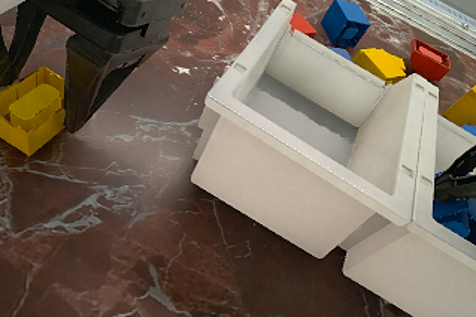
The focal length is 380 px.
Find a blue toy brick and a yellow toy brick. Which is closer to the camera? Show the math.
Blue toy brick: at (345, 21), depth ≈ 40.1 cm
Yellow toy brick: at (27, 117), depth ≈ 21.5 cm
Depths: 21.5 < 40.1
Answer: yellow toy brick
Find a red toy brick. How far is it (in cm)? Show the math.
Pixel: (430, 57)
Endpoints: (410, 52), (447, 72)
Size in pixels = √((447 − 410)² + (72 − 52)²) = 42 px
Real size ≈ 4.9 cm
Depth = focal length × real size ÷ size in pixels = 380 × 4.9 ÷ 42 = 44.3 cm
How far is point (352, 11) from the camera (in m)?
0.414
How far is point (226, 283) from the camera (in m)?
0.222
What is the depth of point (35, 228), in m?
0.204
